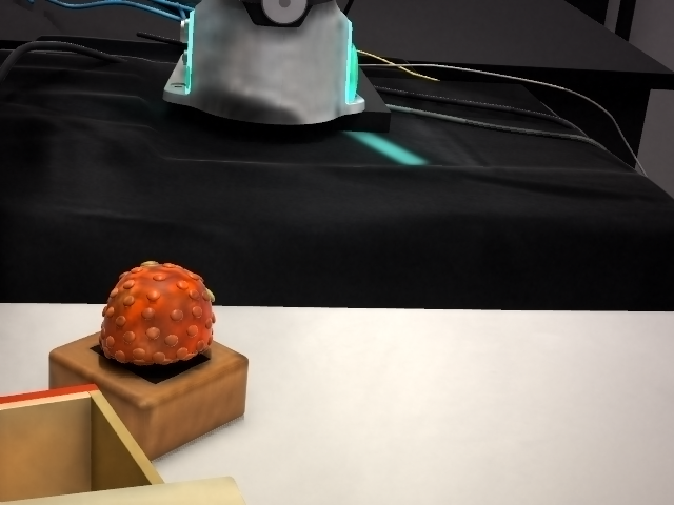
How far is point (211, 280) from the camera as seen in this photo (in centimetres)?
92.2

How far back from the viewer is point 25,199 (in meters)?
0.930

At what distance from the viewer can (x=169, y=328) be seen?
0.717 m

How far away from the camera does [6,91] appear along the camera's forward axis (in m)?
1.168

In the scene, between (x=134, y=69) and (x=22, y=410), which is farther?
(x=134, y=69)

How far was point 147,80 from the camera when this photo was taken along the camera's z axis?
1257mm

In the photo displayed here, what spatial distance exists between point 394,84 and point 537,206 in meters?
0.383

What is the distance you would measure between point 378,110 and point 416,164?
0.101 meters

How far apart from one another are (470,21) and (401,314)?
1.235m

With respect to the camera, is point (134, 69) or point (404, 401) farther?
point (134, 69)

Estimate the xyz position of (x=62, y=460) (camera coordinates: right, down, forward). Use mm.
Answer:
(-134, 101, 614)

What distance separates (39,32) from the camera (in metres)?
1.746

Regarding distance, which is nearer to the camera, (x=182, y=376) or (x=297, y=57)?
(x=182, y=376)

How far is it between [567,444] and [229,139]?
461mm

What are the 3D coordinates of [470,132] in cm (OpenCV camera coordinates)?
(12.8, -11.6, 120.9)

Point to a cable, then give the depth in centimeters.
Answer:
[46,45], 118.7 centimeters

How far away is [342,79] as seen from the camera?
113.5 centimetres

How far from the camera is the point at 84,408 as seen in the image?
0.611 meters
